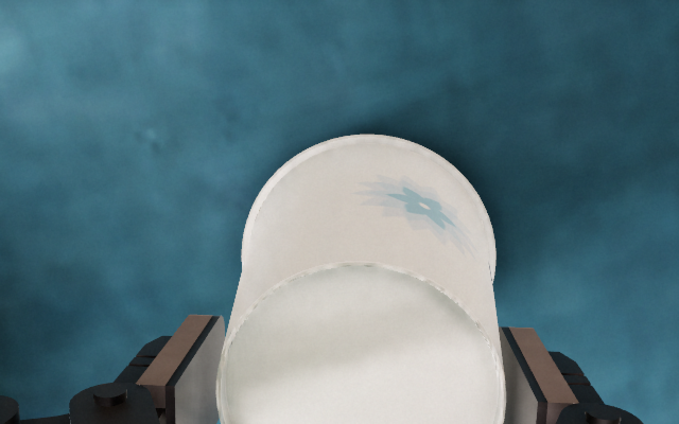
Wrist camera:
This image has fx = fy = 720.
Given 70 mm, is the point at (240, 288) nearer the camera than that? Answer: no
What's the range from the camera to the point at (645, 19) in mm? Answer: around 195 mm
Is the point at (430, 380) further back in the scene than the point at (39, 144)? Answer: no
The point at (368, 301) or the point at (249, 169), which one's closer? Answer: the point at (368, 301)
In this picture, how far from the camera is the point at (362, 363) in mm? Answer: around 135 mm
